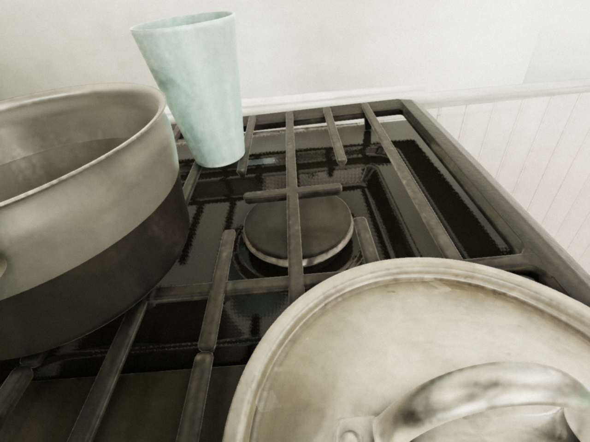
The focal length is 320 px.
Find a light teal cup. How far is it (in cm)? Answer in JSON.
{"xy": [209, 53], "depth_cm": 25.7}
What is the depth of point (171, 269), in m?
0.308
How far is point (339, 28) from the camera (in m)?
0.448
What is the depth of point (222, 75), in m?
0.275
